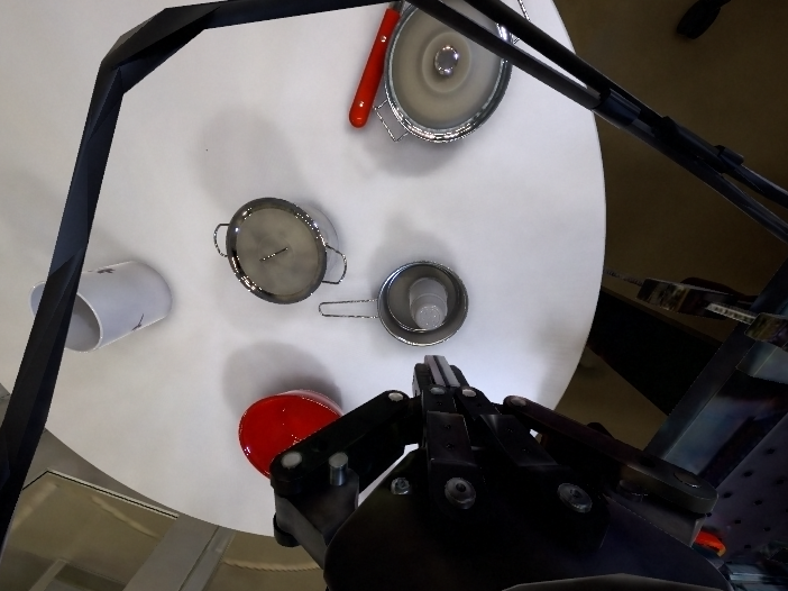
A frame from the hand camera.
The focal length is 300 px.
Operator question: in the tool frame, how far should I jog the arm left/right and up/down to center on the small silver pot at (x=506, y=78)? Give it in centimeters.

right: 7.0, up: 18.9

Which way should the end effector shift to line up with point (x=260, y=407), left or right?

left

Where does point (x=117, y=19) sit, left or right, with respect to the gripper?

left

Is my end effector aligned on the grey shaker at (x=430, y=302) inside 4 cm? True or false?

true

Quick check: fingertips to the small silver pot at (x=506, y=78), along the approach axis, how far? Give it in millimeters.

128

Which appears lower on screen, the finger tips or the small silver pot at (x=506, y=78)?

the finger tips

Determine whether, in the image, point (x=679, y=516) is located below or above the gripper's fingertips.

below

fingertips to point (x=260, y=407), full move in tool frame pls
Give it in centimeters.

left: 18.3, down: 14.5, forward: 18.3

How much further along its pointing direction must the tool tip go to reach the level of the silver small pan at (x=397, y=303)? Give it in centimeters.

19.3

